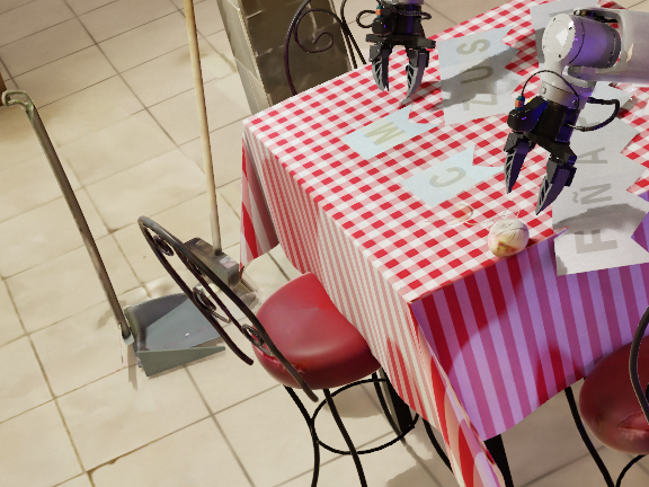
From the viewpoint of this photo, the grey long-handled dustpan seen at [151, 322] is three hundred ninety-nine centimetres away.
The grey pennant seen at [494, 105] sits two hundred eighty-six centimetres from the camera.
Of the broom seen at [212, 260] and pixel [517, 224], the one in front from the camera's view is pixel [517, 224].
